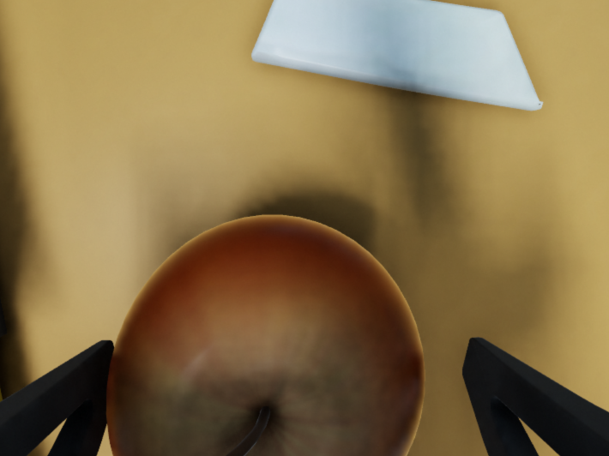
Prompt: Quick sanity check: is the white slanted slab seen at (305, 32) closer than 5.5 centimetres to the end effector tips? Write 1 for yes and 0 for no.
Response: 0

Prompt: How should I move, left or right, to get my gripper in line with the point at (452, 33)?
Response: right

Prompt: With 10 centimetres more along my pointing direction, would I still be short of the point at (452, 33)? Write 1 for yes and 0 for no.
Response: 0

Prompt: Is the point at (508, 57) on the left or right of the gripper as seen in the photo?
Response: right

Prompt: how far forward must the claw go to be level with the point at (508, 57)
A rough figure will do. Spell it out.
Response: six centimetres

